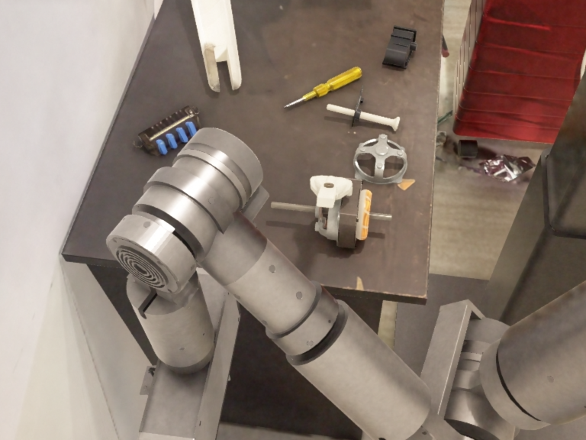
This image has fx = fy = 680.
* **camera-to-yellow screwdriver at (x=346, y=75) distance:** 100.8 centimeters.
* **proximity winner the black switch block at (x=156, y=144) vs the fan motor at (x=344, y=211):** The fan motor.
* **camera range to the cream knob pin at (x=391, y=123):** 95.4 centimeters.
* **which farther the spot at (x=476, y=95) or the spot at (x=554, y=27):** The spot at (x=476, y=95).
